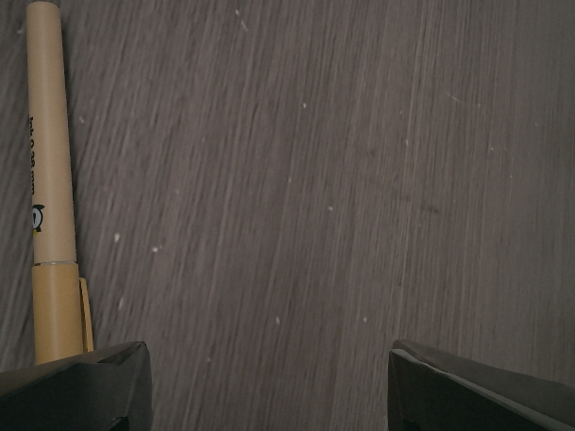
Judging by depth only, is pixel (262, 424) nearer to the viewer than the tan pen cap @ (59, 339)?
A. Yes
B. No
B
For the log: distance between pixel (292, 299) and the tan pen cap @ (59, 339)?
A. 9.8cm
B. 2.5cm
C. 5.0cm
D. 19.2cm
A
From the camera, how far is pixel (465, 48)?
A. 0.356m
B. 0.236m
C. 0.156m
A
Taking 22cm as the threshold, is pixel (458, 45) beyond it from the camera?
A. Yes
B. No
A
